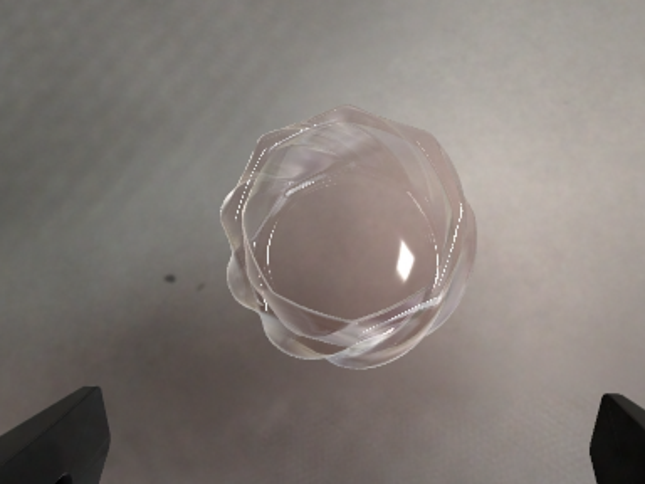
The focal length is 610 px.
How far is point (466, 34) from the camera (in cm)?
22.6
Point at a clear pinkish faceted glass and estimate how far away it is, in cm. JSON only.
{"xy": [368, 187], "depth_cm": 20.0}
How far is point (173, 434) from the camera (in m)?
0.182
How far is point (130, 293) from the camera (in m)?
0.197
